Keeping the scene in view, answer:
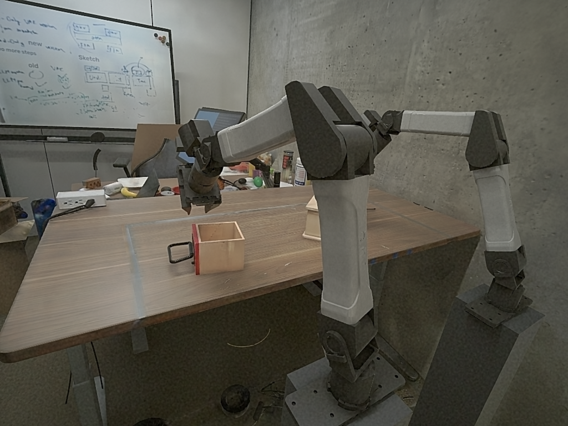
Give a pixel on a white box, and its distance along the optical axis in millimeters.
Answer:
(82, 197), 1017 millimeters

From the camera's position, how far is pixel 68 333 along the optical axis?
515 millimetres

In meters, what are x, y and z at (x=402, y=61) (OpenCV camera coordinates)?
(0.589, -0.751, 1.427)

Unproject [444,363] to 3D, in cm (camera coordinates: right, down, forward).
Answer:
(43.2, 40.5, 77.6)

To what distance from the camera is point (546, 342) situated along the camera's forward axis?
1.044 m

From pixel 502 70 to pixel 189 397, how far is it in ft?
6.117

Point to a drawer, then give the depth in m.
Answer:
(214,252), 0.706 m

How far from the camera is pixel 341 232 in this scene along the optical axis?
0.372 meters

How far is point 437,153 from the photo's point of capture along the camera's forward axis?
132.2 cm

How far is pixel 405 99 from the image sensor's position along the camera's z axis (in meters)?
1.438

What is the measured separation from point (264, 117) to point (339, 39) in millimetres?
1703

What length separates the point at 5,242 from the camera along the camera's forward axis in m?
1.611

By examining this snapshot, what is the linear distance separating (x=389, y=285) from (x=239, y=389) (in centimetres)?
95.7

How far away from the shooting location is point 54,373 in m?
1.363

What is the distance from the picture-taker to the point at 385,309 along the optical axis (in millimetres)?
1696

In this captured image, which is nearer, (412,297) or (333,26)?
(412,297)

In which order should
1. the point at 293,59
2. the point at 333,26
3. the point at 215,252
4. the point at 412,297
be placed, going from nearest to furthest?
the point at 215,252
the point at 412,297
the point at 333,26
the point at 293,59

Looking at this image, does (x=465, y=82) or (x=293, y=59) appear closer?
(x=465, y=82)

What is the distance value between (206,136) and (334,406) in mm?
512
